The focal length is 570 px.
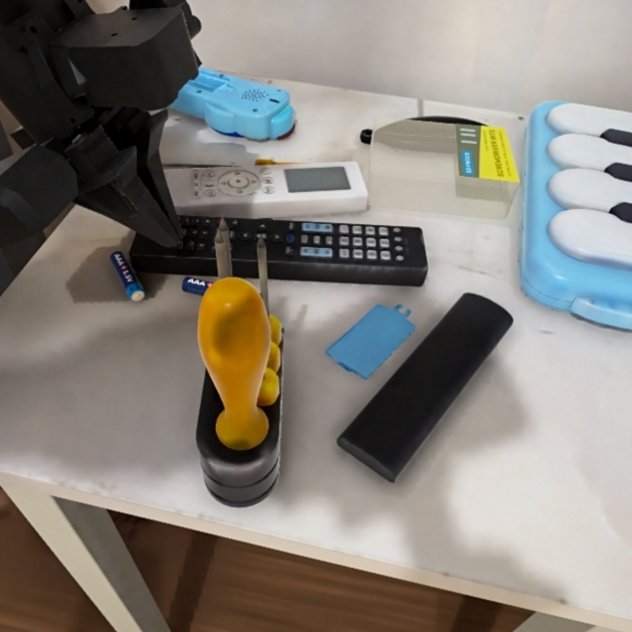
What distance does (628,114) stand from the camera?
52.8 centimetres

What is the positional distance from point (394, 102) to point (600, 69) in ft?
0.73

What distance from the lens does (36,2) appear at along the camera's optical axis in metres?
0.28

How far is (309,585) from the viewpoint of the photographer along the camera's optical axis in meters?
0.96

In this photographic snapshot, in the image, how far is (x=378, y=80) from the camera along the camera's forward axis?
26.39 inches

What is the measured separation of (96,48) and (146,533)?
0.92 meters

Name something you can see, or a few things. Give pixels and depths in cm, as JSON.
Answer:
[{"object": "black elongated bar", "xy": [403, 397], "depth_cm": 33.6}, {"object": "large yellow screwdriver", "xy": [232, 334], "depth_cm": 20.9}, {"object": "clear plastic case", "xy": [400, 163], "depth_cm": 46.1}, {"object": "blue toy piano", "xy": [587, 221], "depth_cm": 41.5}, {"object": "blue toy phone", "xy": [236, 101], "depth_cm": 53.2}]

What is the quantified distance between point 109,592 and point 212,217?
381 mm

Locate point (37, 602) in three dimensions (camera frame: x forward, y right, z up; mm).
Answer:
(920, -454, -467)

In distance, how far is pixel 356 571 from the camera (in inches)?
38.40

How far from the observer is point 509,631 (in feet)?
3.02

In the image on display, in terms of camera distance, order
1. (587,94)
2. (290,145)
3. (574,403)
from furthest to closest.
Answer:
(587,94) > (290,145) > (574,403)

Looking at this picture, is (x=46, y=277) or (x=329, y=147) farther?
(x=329, y=147)

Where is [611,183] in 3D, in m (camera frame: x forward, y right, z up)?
(0.449, 0.228, 0.102)

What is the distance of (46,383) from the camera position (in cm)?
34.7

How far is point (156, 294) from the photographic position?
402mm

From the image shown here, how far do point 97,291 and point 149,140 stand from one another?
12.3 centimetres

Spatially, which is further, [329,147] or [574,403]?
[329,147]
